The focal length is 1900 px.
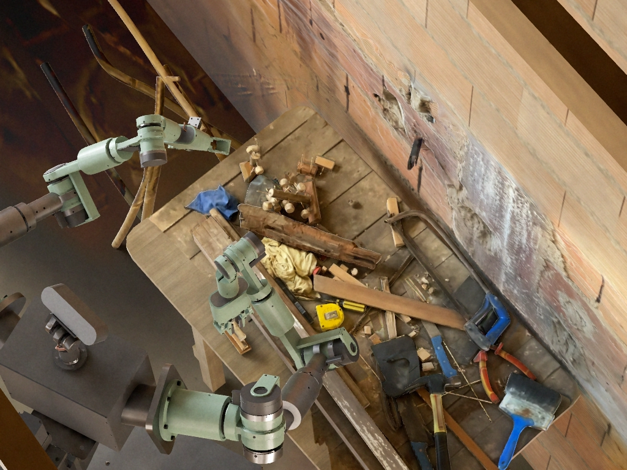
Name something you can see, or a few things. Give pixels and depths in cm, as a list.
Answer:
- yellow cloth (283, 267): 454.7 cm
- wide brown slat (398, 304): 451.3 cm
- rough brown log (290, 234): 456.9 cm
- weathered wooden strip (388, 460): 430.1 cm
- dark grey slab (393, 362): 445.2 cm

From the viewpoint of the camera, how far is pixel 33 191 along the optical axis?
564.4 cm

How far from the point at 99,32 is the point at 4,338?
6.717 ft

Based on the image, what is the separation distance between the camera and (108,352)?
3919mm

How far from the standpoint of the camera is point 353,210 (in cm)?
464.0

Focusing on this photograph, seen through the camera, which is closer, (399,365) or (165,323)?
(399,365)

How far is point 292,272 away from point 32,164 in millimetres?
1418

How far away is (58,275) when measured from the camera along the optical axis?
552.7cm

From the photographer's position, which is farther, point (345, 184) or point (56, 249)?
point (56, 249)

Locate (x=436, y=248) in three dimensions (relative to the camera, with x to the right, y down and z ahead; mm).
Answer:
(297, 33, 4591)

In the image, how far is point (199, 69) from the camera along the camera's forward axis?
580.7cm

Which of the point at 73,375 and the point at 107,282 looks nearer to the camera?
the point at 73,375

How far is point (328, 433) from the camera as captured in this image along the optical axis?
440.0 cm

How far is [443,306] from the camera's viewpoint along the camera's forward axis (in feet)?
14.800

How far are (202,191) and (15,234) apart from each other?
0.602 metres

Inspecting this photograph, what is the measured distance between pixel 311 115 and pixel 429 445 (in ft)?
2.988

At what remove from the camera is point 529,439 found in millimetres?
4382

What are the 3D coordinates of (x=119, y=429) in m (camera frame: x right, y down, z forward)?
(-0.407, 0.408, 3.986)
